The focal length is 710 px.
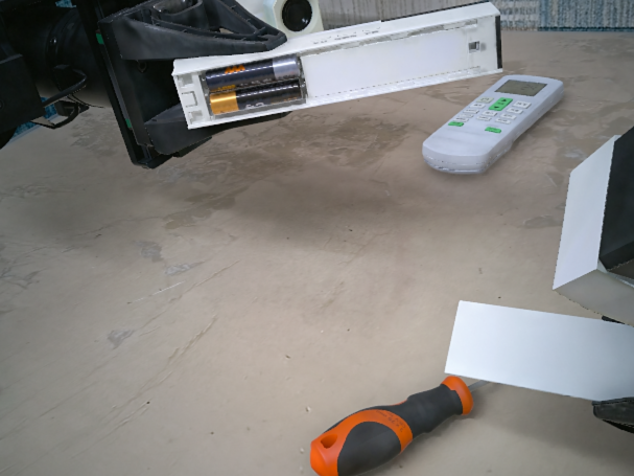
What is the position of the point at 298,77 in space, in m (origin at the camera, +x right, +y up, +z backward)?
(-0.009, 0.075, -0.334)

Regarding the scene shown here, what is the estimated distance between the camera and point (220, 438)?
0.355 metres

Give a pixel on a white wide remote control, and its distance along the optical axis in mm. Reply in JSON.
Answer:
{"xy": [470, 128], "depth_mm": 537}

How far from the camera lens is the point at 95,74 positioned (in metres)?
0.384

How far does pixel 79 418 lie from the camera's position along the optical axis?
386mm

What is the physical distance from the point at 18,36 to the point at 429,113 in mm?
337

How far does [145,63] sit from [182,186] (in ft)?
0.772

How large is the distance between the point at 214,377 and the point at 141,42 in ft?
0.593

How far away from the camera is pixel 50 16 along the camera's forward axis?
1.370ft

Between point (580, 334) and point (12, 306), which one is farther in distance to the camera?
point (12, 306)

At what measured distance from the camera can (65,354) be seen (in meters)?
0.436

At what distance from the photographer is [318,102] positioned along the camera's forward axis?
1.097ft

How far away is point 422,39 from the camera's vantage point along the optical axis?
12.61 inches

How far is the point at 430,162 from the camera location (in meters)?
0.528

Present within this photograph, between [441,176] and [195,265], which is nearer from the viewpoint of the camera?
[195,265]

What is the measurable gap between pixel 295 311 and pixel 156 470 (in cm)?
12.5

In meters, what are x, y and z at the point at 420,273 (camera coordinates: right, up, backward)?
(0.063, -0.022, -0.433)

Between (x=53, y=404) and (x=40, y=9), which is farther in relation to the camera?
(x=40, y=9)
